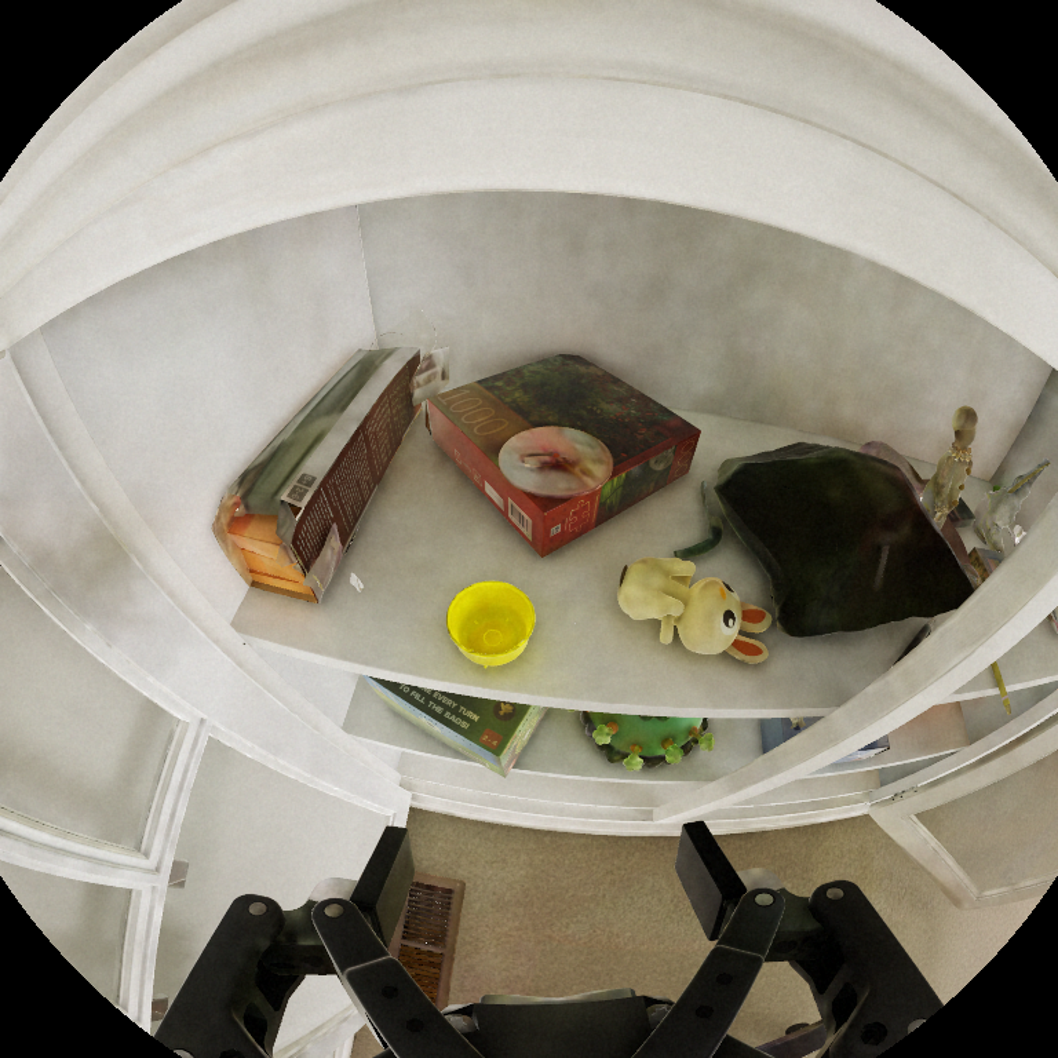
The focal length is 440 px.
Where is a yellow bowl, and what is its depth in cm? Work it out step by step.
Pixel: (482, 613)
Endpoints: (461, 590), (521, 651)
Size in the image = sqrt((521 - 461)^2 + (651 - 590)^2) = 86 px
True size ≈ 6.0 cm
Distance = focal length * true size / size in the image = 440 * 6.0 / 86 = 30.7 cm
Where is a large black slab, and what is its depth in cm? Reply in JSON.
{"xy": [827, 546], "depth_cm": 28.6}
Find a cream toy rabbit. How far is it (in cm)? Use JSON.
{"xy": [701, 624], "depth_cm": 27.7}
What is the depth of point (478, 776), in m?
0.737
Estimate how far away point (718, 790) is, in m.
0.449
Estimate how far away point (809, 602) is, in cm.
28.1
